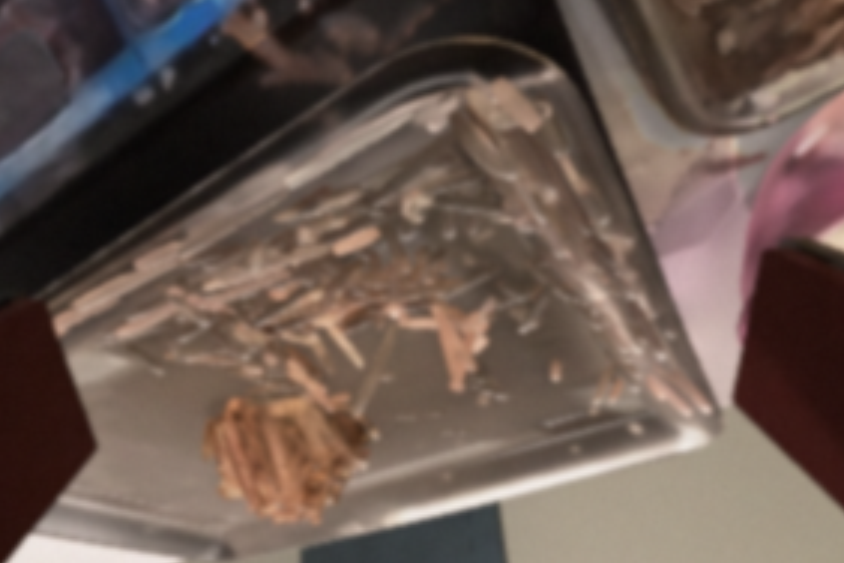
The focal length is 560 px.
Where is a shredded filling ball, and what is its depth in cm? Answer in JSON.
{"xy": [297, 462], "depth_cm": 21.3}
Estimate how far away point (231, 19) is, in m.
0.127
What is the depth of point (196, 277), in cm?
15.6
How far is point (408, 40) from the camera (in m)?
0.128
